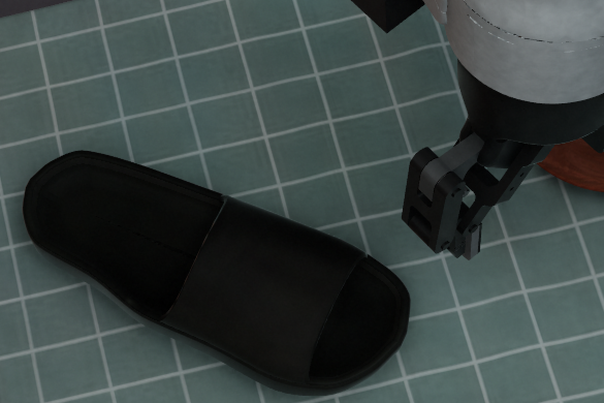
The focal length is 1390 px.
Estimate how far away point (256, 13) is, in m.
1.018
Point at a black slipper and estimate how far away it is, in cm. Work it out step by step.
Location: (201, 250)
Edge pixels: (31, 177), (392, 356)
Apparent span = sqrt((392 - 31)^2 + (356 - 177)^2) = 403 px
Physical span ≈ 27.1 cm
Distance = focal length * physical span / apparent span = 1390 * 27.1 / 403 = 93.5 cm
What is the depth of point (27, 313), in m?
0.950
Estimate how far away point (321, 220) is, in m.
0.960
